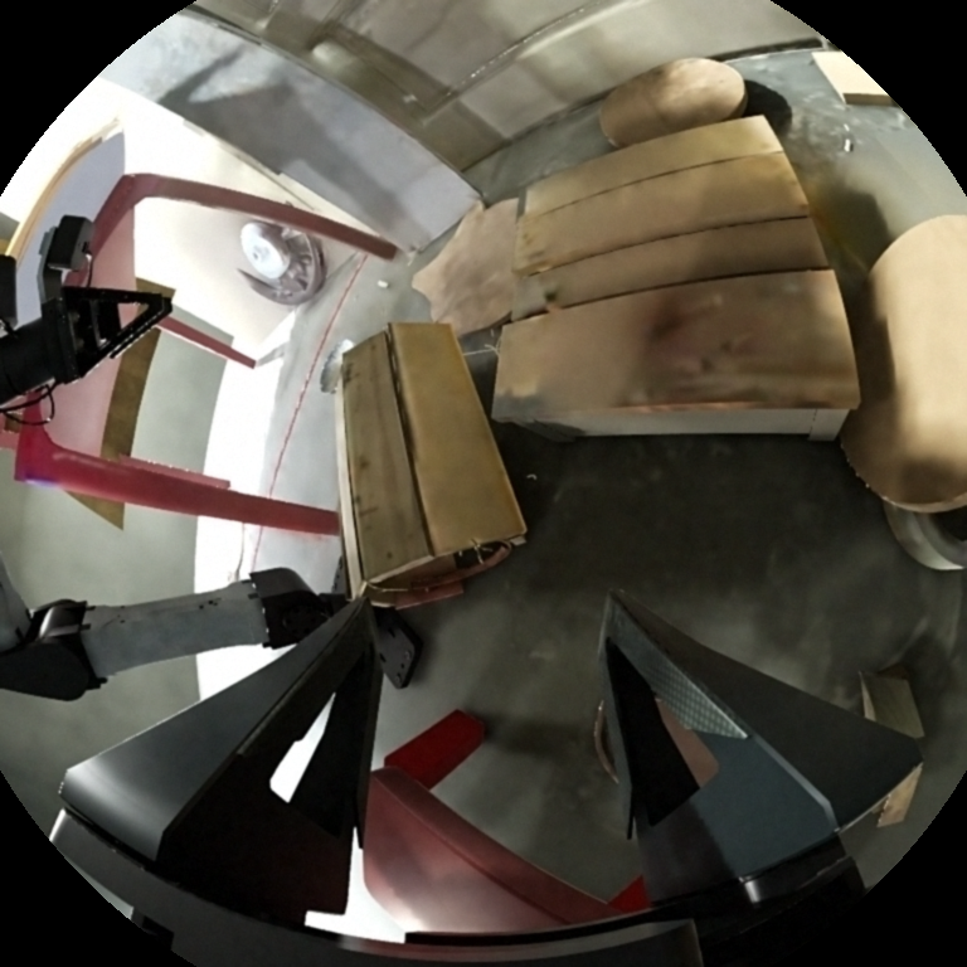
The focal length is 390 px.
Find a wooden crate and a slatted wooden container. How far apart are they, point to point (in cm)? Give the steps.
Wooden crate: pixel (734, 353), depth ≈ 15.4 cm
Slatted wooden container: pixel (408, 528), depth ≈ 23.9 cm
Difference in the image plane ≈ 19.3 cm
Depth difference = 23.9 - 15.4 = 8.5 cm
Distance = sqrt(difference in the image plane^2 + depth difference^2) = sqrt(19.3^2 + 8.5^2) = 21.1 cm
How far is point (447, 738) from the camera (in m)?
0.290
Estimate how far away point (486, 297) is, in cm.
39.2
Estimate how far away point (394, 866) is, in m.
0.195
